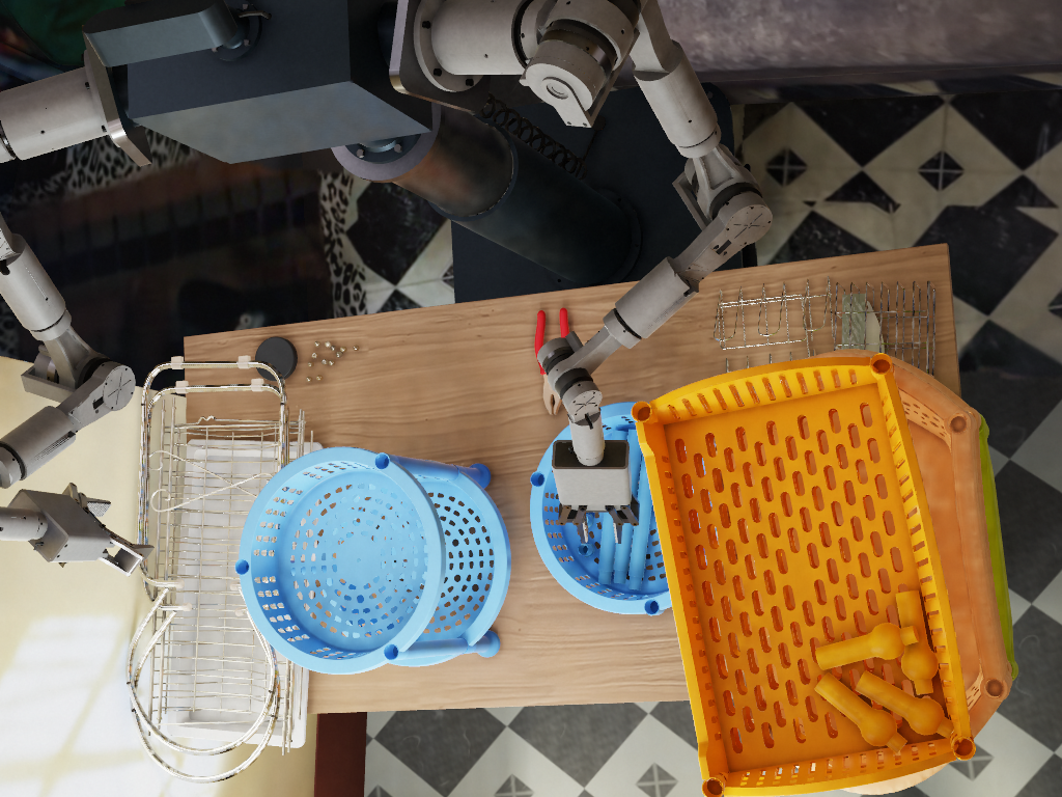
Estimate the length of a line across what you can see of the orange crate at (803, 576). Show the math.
Actual size ≈ 30.3 cm
Edge pixels: (671, 601), (938, 551)
Apparent size = sqrt((938 - 671)^2 + (601 - 551)^2) = 272 px
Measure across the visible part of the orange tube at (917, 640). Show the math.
Actual size ≈ 11.3 cm
Edge pixels: (914, 590), (922, 694)
Apparent size = sqrt((922 - 914)^2 + (694 - 590)^2) = 104 px
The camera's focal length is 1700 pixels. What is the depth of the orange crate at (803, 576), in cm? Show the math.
Distance = focal length * actual size / apparent size = 1700 * 30.3 / 272 = 189.4 cm
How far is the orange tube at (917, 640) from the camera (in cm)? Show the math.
Distance = focal length * actual size / apparent size = 1700 * 11.3 / 104 = 184.7 cm
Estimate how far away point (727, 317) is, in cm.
238.4
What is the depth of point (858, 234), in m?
3.06
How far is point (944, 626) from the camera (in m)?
1.77
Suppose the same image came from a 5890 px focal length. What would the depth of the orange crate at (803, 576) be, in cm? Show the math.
Distance = focal length * actual size / apparent size = 5890 * 30.3 / 272 = 656.1 cm
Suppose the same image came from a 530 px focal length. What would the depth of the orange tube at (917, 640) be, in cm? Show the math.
Distance = focal length * actual size / apparent size = 530 * 11.3 / 104 = 57.6 cm
